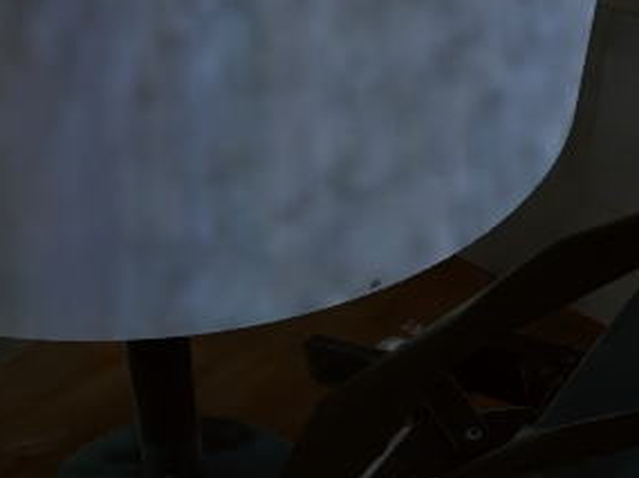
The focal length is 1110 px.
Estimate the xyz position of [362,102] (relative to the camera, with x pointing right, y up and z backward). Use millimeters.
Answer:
(8, 27, -226)

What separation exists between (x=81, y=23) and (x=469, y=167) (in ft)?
0.33

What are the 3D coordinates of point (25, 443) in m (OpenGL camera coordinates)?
(-0.160, -0.111, -0.589)

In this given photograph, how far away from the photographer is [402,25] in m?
0.22

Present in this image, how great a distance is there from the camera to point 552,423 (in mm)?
246

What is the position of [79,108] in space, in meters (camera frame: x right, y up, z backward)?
(-0.044, 0.024, -0.205)

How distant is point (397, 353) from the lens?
13.1cm

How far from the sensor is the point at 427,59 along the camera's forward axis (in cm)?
23.0

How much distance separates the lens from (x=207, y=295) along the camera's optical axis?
23.5cm

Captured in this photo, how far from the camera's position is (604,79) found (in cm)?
68.7

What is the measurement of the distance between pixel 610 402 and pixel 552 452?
0.08 metres

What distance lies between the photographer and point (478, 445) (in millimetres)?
359

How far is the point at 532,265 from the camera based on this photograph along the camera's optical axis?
131 mm

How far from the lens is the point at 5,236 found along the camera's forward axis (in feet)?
0.72
